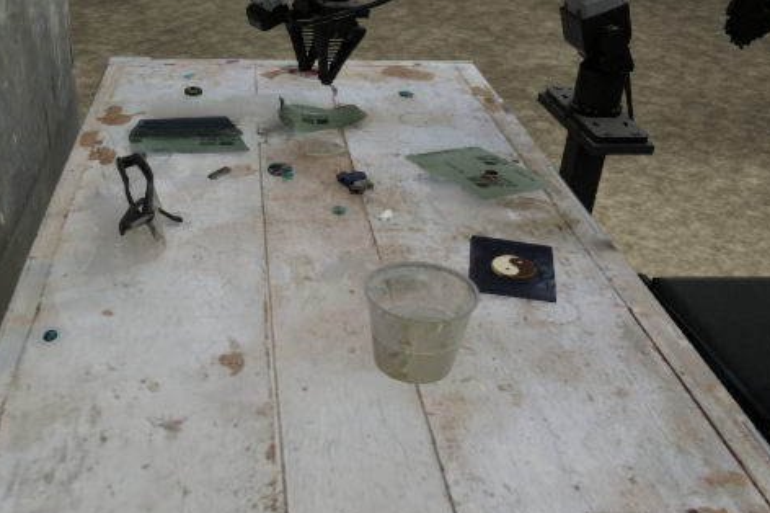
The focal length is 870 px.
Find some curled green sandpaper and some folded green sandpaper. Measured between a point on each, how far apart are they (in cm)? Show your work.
Curled green sandpaper: at (353, 111), depth ~ 117.1 cm
Folded green sandpaper: at (154, 138), depth ~ 109.4 cm
Gap in the image plane ~ 26.3 cm
Depth gap = 117.1 - 109.4 = 7.7 cm
Distance = sqrt(gap in the image plane**2 + depth gap**2) = sqrt(26.3**2 + 7.7**2) = 27.4 cm
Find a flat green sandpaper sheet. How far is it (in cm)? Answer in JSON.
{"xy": [451, 162], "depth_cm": 104.6}
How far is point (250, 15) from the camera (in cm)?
103.4
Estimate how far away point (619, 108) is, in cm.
115.7
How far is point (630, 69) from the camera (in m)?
1.109
